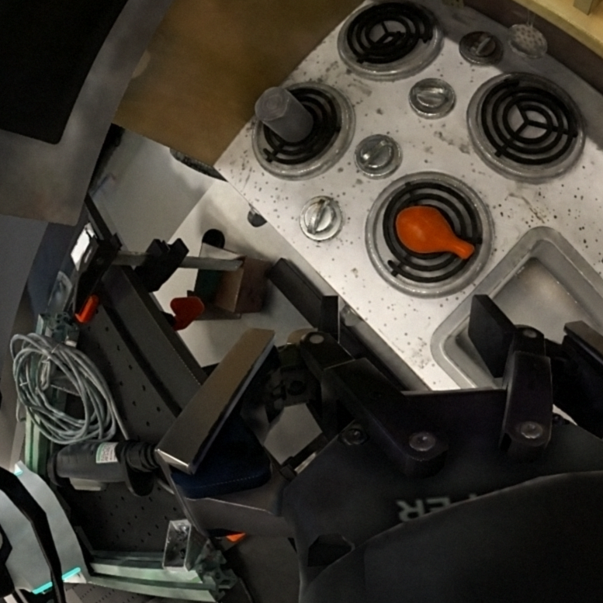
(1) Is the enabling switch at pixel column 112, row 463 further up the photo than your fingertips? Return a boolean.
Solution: False.
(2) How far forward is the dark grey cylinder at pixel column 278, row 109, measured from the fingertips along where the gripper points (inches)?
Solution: Around 9.5 in to go.
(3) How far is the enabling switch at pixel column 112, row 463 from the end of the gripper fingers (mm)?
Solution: Close to 308 mm.
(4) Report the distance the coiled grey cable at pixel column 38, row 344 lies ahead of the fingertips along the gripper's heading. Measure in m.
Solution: Approximately 0.079 m.
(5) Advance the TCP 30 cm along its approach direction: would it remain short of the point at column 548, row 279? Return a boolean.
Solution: False
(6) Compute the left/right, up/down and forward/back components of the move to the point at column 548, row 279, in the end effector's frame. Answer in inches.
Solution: Go 8.5 in right, 2.7 in down and 8.5 in forward.
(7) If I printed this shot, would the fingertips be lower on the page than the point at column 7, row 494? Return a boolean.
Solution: False.
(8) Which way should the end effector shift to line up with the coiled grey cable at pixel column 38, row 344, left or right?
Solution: From what I can see, left.
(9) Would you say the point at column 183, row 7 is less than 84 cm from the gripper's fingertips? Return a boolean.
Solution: True
